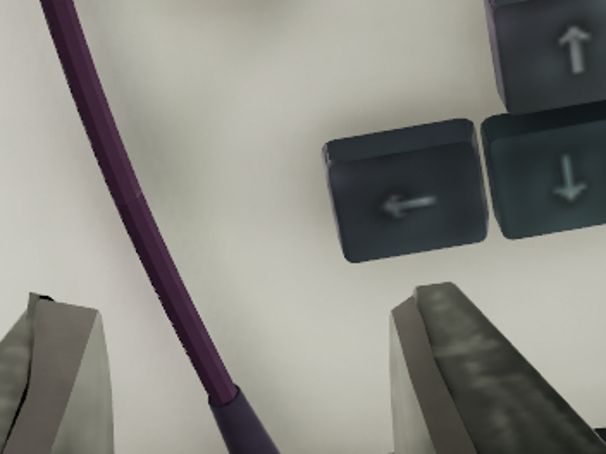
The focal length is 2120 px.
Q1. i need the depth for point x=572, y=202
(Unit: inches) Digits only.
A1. 8.8

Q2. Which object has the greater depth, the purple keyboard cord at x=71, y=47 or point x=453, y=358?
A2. purple keyboard cord at x=71, y=47

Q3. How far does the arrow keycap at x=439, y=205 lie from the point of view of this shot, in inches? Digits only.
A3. 8.8

